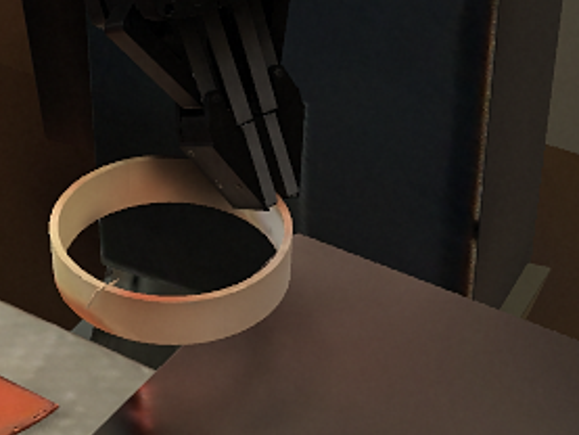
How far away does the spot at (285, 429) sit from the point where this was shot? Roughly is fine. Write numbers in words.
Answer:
fifty-three centimetres
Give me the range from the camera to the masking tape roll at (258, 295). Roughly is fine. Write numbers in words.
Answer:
fifty centimetres
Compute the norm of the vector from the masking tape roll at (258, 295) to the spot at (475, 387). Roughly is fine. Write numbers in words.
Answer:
eleven centimetres
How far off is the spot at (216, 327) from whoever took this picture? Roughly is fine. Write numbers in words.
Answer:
fifty centimetres
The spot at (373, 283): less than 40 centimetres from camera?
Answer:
nope
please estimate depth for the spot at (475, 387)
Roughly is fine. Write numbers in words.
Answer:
fifty-five centimetres
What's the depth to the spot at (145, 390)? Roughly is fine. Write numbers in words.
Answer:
fifty-four centimetres
